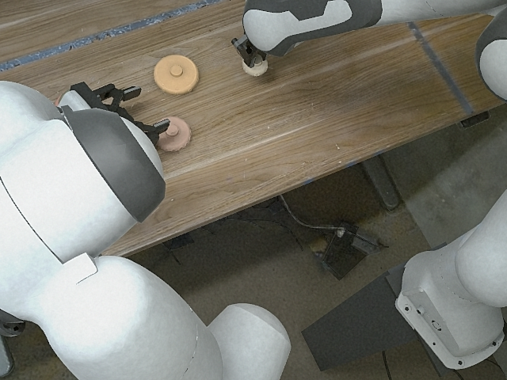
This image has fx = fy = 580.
Determine whether the yellow orange ring located at (178, 80) is wider than 2 in. Reply YES or NO.
YES
What's the depth to the yellow orange ring located at (178, 80)?
47.1 in
How far is the yellow orange ring located at (178, 80) from the small cream ring located at (260, 66)?
6.9 in
